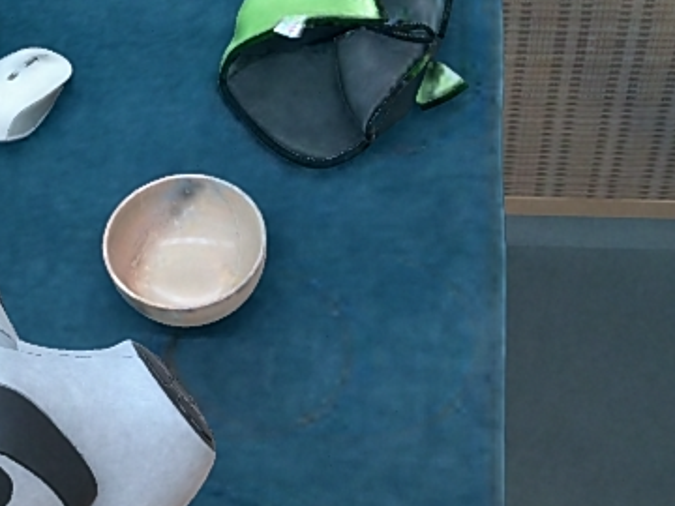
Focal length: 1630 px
Question: What's the camera's distance to the white computer mouse located at (17, 81)? (in meters) A rough figure will do. Number only.
Answer: 1.3

Question: What's the camera's distance to pixel (338, 59)? (in meters) A rough figure will do. Number only.
Answer: 1.3

Question: What's the camera's distance to pixel (113, 272)? (in meters) A rough figure will do. Number only.
Answer: 1.2

Question: What's the camera's distance to pixel (66, 355)? (in meters) A rough figure will do. Number only.
Answer: 0.8

Question: What's the camera's distance to the beige bowl located at (188, 229)? (in meters) A rough figure will do. Number only.
Answer: 1.2

Question: What's the camera's distance to pixel (439, 0)? (in meters) A rough figure will do. Number only.
Answer: 1.4

Question: Between pixel (19, 383) and pixel (216, 201), what's closest to the camera?
Answer: pixel (19, 383)

Question: What's the z-distance of pixel (201, 267) from the camera? (in meters) A rough figure will do. Number only.
Answer: 1.2

